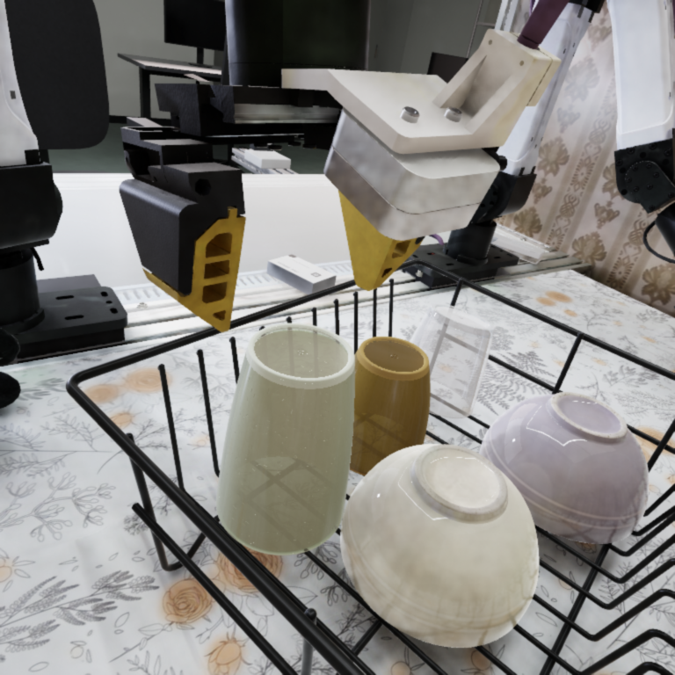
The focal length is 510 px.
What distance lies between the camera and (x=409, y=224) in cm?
15.2

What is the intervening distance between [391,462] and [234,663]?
132mm

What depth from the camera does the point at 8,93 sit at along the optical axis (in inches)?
13.49

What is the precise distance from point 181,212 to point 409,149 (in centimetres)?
7.8

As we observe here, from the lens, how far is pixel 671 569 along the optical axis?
0.360 metres

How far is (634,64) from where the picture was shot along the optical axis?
0.555 m

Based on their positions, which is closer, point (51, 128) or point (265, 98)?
point (265, 98)

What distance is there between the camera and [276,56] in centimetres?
18.4

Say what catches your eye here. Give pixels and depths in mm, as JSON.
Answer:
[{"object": "light purple bowl", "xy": [538, 445], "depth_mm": 335}, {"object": "black wire dish rack", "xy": [331, 652], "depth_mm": 158}, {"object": "small white box", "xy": [296, 273], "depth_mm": 645}, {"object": "cream white bowl", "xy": [420, 540], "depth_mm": 253}, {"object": "tall pale green cup", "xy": [310, 383], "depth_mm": 243}]

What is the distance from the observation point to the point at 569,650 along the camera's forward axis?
296 millimetres

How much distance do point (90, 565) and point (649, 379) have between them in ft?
1.970

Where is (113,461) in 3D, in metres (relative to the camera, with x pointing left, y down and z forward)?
(0.160, 0.089, 0.362)

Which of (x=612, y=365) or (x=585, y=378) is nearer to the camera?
(x=585, y=378)

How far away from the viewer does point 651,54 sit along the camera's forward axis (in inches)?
21.36

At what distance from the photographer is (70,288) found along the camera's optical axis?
524 millimetres

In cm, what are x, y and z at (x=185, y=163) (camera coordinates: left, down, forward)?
(5.6, -6.3, 18.5)

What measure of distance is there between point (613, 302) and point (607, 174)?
26.5cm

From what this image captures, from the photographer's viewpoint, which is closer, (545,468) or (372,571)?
(372,571)
